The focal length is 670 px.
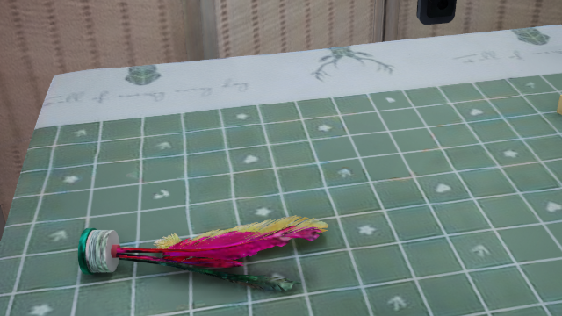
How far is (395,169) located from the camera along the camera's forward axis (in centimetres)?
72.9

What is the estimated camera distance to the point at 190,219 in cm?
67.1

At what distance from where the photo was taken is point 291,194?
699 millimetres

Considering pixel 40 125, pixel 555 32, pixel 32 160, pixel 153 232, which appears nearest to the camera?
pixel 153 232

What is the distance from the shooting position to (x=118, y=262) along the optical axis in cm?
62.0

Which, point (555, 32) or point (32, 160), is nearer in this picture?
point (32, 160)

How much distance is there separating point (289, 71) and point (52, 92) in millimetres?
327

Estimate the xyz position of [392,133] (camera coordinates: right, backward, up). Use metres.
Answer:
(0.132, -0.792, 0.029)

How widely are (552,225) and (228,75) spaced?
481 millimetres

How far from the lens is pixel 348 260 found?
611 mm

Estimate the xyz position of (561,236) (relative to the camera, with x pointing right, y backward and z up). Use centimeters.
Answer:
(26.2, -62.7, -7.3)

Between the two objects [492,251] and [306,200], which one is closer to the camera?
[492,251]

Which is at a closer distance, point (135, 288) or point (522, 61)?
point (135, 288)

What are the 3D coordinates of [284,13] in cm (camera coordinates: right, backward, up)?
(0.7, -118.1, 25.4)

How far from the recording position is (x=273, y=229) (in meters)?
0.627

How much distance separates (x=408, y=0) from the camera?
4.436ft

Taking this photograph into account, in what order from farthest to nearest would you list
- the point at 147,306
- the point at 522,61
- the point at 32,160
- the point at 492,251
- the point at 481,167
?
the point at 522,61 > the point at 32,160 > the point at 481,167 > the point at 492,251 > the point at 147,306

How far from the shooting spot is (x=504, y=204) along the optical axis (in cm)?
67.1

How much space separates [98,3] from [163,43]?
11.8 cm

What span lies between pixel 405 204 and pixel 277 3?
590 millimetres

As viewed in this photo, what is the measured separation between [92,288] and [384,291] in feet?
0.840

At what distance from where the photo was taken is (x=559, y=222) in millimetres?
644

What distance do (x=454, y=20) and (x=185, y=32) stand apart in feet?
1.878
